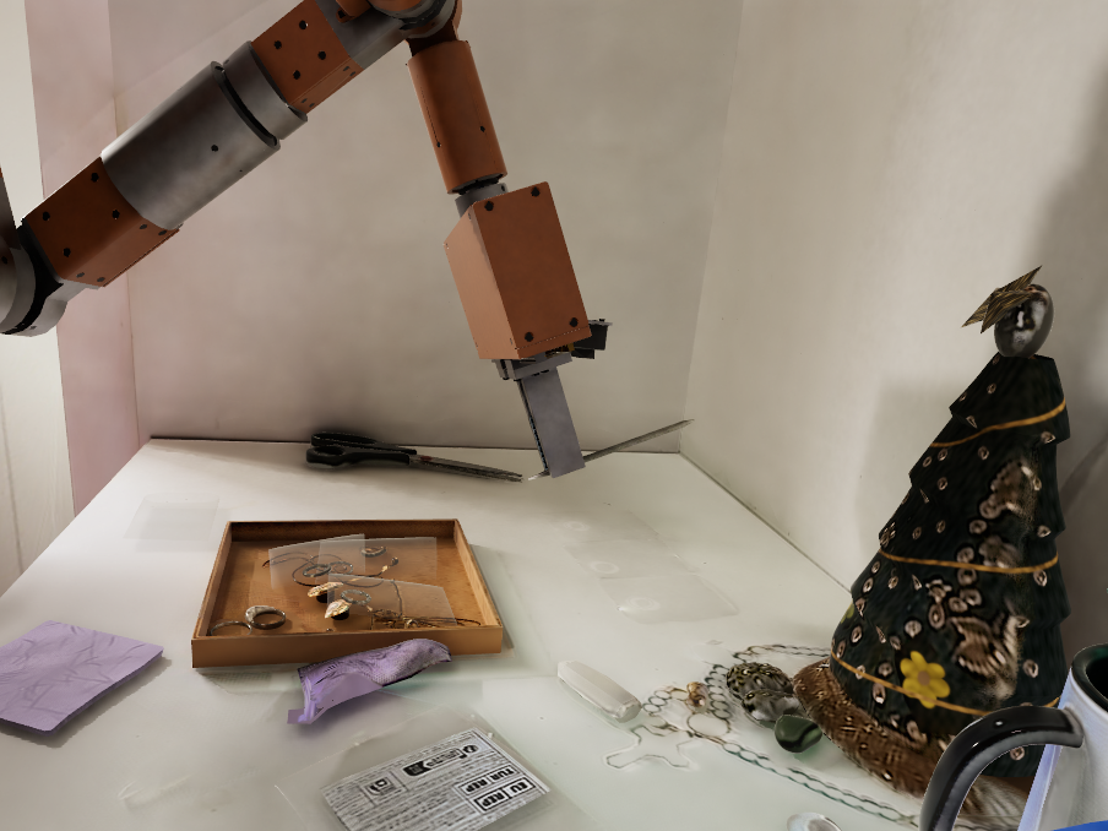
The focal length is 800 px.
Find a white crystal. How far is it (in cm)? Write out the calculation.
Pixel: (577, 673)
Edges: (558, 663), (637, 715)
Apparent span = sqrt((637 - 558)^2 + (715 - 663)^2) = 95 px
Actual span: about 5.1 cm
Distance from the camera = focal length * actual span / apparent span = 800 * 5.1 / 95 = 42.9 cm
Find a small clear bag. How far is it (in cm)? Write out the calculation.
Pixel: (173, 510)
Edges: (134, 514), (214, 517)
Apparent span = sqrt((214 - 134)^2 + (517 - 514)^2) = 80 px
Actual span: about 5.5 cm
Distance from the camera = focal length * actual span / apparent span = 800 * 5.5 / 80 = 55.0 cm
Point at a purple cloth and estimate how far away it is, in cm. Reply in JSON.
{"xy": [87, 664], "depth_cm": 40.0}
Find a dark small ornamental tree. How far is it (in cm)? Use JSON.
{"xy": [944, 557], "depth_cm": 36.7}
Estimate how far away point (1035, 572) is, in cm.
34.3
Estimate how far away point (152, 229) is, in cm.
49.3
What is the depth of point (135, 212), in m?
0.474
